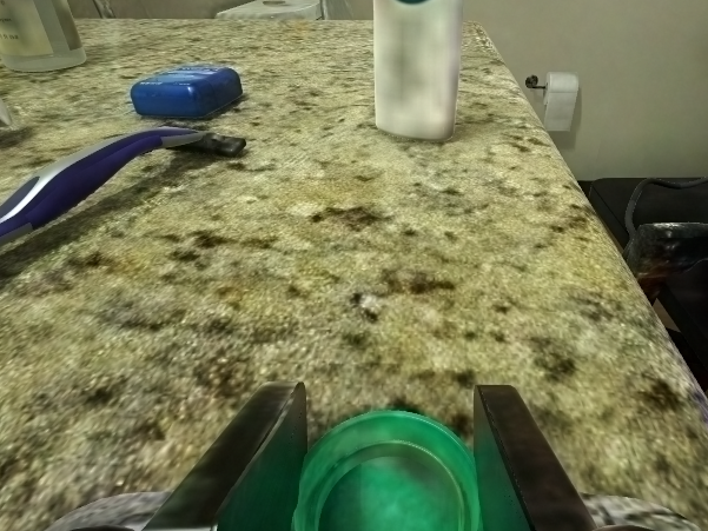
The straight-line distance between the gripper tips and the blue dental floss box seen at (x=191, y=92) is 8.8 inches.
The straight-line distance between the gripper tips and the small bottle seen at (x=404, y=107) is 6.5 inches.
